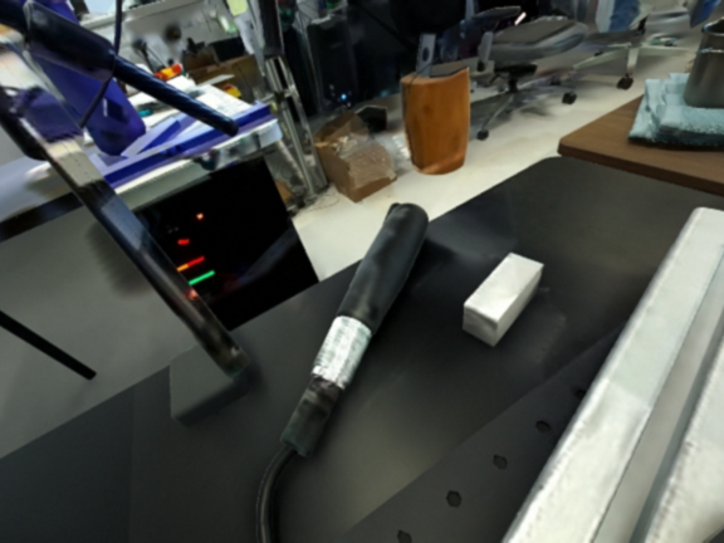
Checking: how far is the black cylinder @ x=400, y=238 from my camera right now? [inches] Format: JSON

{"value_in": 9.0}

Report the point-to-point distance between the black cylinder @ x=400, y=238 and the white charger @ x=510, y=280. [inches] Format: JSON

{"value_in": 3.0}

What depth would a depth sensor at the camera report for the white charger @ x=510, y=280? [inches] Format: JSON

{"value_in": 7.4}

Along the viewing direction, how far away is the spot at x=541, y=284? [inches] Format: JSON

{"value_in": 8.5}

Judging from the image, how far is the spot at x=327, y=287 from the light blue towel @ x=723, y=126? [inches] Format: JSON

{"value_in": 15.8}

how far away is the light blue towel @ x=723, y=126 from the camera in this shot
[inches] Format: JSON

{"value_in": 12.5}

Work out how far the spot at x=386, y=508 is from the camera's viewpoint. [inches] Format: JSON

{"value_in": 5.3}

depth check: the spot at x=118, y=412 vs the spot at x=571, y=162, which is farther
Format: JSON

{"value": "spot at x=571, y=162"}

